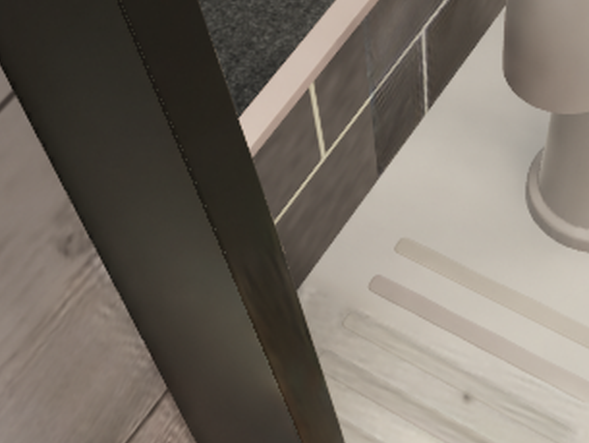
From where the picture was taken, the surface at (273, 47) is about 116.2 cm away.
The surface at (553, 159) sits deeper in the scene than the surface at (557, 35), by 16.4 cm.
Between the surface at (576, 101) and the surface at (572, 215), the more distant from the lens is the surface at (572, 215).
